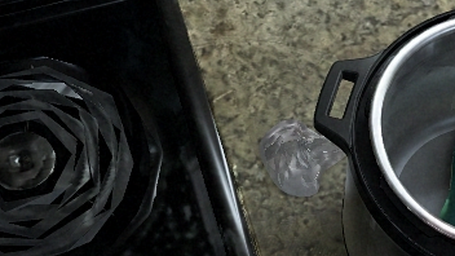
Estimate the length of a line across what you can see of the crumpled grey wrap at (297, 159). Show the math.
Real span: about 6.4 cm
Edge pixels: (265, 135), (321, 177)
Span in the image = sqrt((321 - 265)^2 + (177 - 135)^2) = 70 px
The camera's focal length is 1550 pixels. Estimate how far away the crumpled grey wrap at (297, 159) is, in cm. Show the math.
Distance from the camera = focal length * real span / span in the image = 1550 * 6.4 / 70 = 141.7 cm
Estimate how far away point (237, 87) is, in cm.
141.1
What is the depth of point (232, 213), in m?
1.280
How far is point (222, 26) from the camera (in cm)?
144.9
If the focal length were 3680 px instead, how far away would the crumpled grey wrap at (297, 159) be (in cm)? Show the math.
Distance from the camera = focal length * real span / span in the image = 3680 * 6.4 / 70 = 336.5 cm
